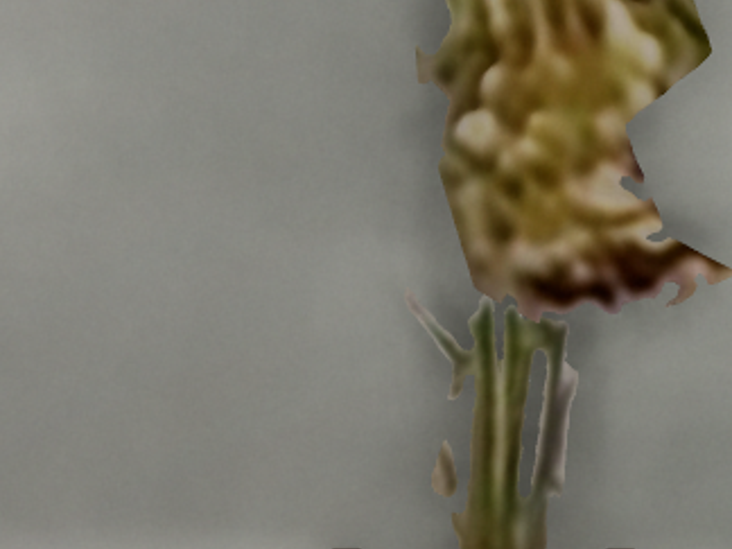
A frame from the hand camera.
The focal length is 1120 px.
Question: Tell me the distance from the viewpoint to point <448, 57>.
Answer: approximately 15.3 centimetres

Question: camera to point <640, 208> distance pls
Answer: approximately 15.4 centimetres

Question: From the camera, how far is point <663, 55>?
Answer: approximately 14.5 centimetres

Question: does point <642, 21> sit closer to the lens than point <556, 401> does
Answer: yes

